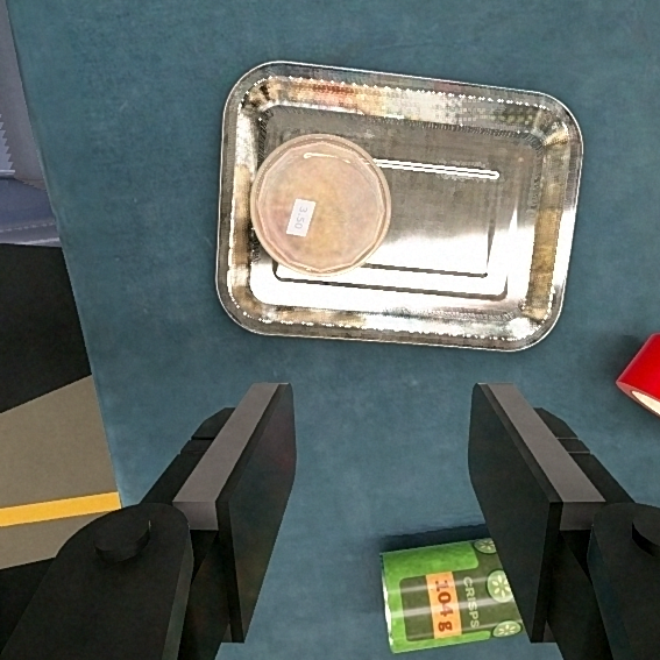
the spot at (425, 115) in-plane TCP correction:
37 mm to the right / 99 mm up
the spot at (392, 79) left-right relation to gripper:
Right
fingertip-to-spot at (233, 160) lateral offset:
99 mm to the left
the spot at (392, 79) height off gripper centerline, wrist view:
120 mm up
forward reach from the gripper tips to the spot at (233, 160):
251 mm
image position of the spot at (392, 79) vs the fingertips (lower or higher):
Higher
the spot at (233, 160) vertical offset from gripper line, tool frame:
67 mm up
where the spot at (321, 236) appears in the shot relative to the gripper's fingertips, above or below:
Above
